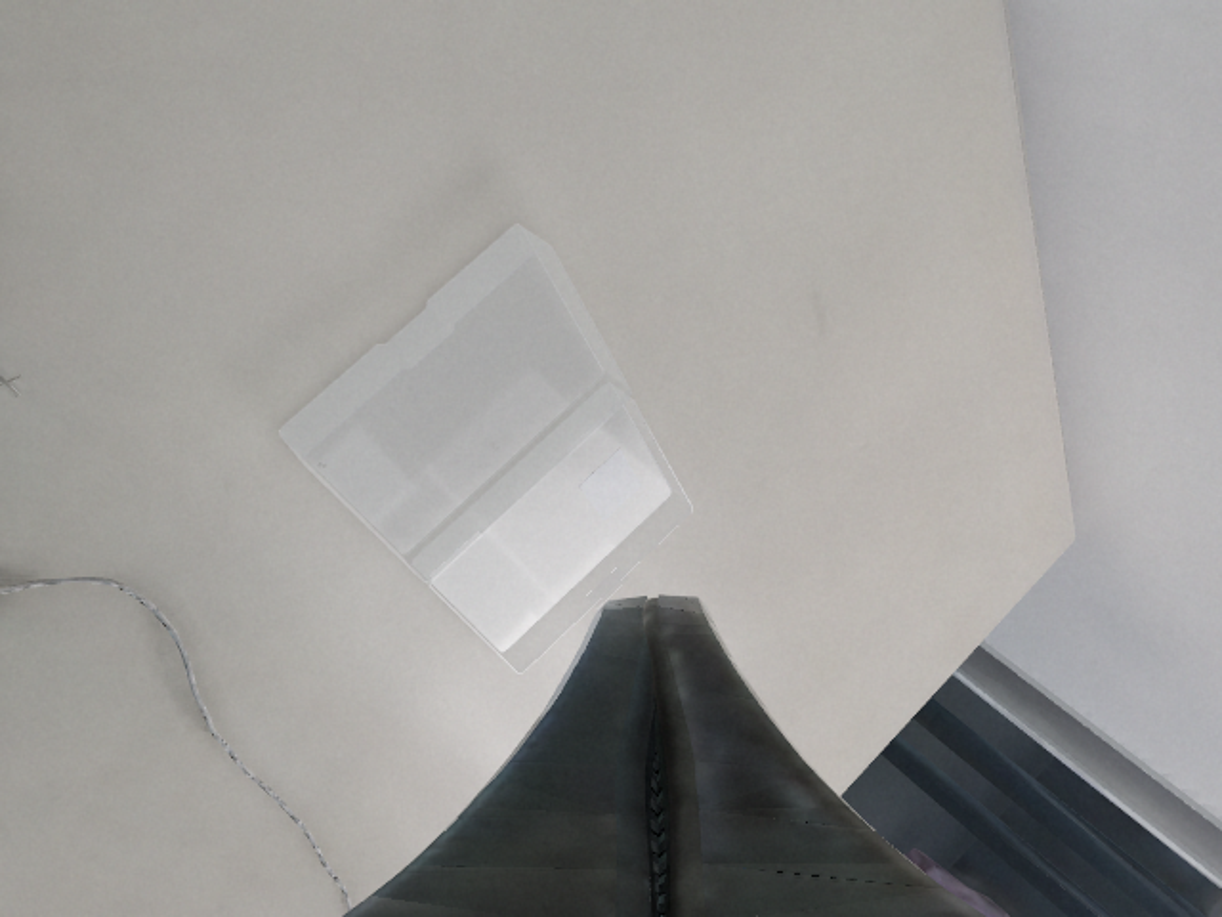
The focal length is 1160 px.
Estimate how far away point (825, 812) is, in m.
0.08
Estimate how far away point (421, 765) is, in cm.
52.7
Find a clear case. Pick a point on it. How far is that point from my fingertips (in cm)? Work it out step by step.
Where the fingertips would meet: at (652, 677), depth ≈ 12.5 cm
Clear case: at (478, 442), depth ≈ 43.6 cm
Forward = object depth − fingertip depth = 43.6 − 12.5 = 31.1 cm
Right of the fingertips ≈ -5.5 cm
Down from the fingertips ≈ -3.0 cm
Total distance = √(forward² + right² + down²) = √(31.1² + (-5.5)² + (-3.0)²) = 31.7 cm
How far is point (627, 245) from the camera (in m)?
0.43
